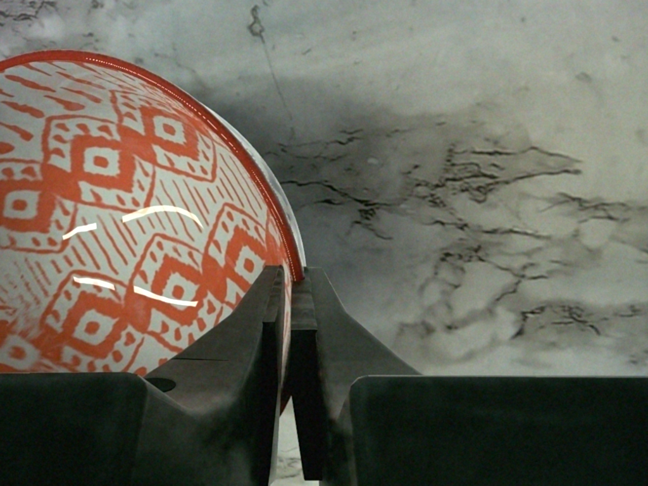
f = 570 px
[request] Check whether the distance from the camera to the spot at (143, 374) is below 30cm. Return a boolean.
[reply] True
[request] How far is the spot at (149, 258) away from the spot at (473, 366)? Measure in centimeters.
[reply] Approximately 11.8cm
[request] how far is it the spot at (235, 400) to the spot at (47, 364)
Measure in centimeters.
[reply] Approximately 13.9cm
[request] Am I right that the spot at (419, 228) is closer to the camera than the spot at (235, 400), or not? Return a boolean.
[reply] False
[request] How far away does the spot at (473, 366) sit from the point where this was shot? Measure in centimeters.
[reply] Approximately 20.1cm
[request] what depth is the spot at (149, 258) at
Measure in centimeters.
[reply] Approximately 19.5cm
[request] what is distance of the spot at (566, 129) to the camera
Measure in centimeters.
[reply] Approximately 17.0cm
